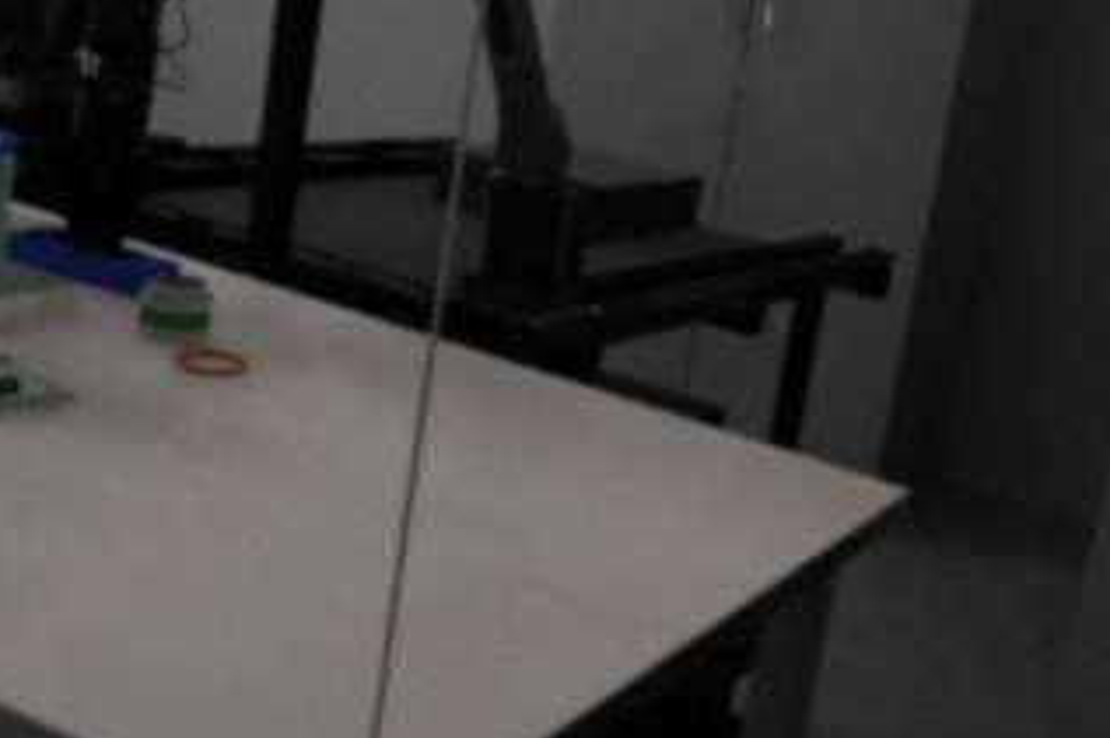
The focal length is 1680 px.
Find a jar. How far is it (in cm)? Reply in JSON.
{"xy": [169, 320], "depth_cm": 126.3}
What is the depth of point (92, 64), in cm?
135.9
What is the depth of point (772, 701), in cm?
123.9
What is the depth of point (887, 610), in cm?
303.6
